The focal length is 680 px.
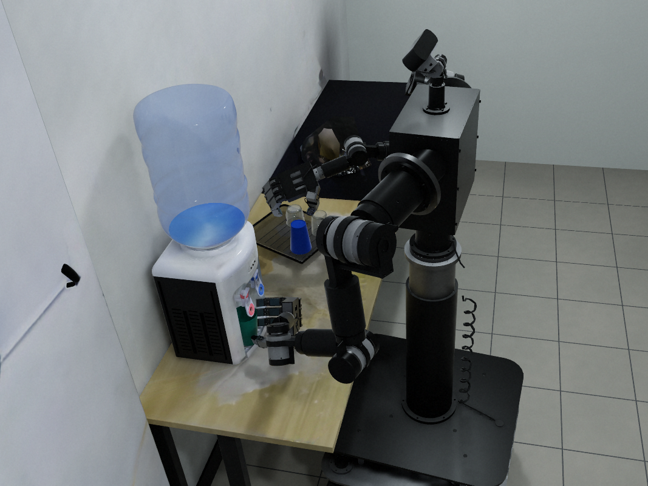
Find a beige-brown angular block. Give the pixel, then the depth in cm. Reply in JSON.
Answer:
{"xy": [333, 148], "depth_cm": 297.5}

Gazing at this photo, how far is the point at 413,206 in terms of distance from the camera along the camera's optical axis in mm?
1559

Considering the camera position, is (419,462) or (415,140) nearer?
(415,140)

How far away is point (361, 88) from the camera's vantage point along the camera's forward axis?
372.4 cm

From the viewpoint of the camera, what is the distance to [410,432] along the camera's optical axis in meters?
2.270

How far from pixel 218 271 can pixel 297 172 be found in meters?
0.581

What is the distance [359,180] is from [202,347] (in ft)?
3.793

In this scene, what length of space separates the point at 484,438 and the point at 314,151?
1.452 metres

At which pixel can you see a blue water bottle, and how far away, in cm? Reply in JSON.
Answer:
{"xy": [178, 145], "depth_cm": 170.3}

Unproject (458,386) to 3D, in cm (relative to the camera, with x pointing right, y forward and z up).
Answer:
(47.9, 241.5, -51.0)

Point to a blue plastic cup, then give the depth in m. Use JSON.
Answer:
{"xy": [299, 245], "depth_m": 2.514}

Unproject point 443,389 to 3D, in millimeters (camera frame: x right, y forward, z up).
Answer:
(389, 2227, -480)

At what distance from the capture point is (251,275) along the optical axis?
204.0cm

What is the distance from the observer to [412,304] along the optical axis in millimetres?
2038

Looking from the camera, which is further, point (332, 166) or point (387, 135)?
point (387, 135)

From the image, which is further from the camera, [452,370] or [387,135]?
[387,135]

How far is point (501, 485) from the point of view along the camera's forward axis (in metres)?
2.279

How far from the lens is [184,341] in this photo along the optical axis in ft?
6.917

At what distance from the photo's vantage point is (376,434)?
2.277 metres

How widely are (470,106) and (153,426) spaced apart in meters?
1.293
